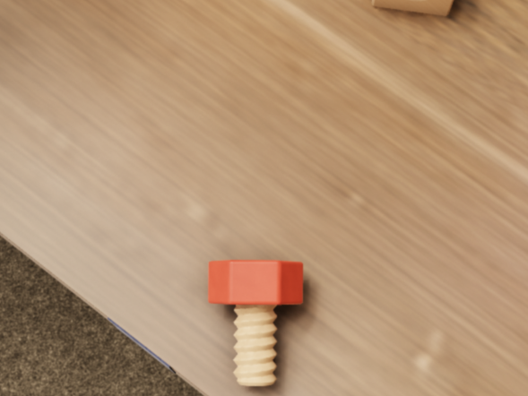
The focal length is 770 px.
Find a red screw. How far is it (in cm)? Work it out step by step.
Pixel: (255, 334)
Endpoints: (255, 260), (255, 385)
Apparent size = 385 − 260 = 125 px
Actual size ≈ 3.6 cm
Depth = focal length × actual size / apparent size = 770 × 3.6 / 125 = 22.2 cm
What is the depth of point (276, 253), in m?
0.237
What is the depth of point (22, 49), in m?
0.250
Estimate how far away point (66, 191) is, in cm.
23.8
